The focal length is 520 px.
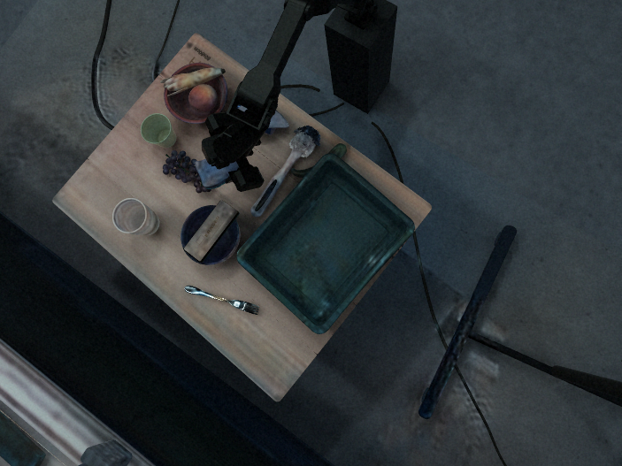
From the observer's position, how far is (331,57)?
5.029 feet

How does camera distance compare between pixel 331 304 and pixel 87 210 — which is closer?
pixel 331 304

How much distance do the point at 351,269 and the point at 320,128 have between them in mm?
369

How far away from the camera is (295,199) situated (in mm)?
1244

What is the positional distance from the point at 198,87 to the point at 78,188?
1.383ft

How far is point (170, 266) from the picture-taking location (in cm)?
130.1

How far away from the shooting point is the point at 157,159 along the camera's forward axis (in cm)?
135.1

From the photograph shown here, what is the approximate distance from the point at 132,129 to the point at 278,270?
55.1 cm

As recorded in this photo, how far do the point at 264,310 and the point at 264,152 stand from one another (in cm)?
40.2

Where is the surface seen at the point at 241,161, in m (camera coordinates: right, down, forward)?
(-0.151, -0.155, 1.111)

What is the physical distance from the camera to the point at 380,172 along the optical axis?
128.5 centimetres

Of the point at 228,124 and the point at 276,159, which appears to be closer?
the point at 228,124

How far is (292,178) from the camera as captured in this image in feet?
4.28

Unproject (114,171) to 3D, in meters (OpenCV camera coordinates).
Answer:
(-0.519, -0.161, 1.357)

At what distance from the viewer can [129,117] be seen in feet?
4.52

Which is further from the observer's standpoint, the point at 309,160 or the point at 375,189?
the point at 309,160

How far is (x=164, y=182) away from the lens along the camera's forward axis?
1339 millimetres
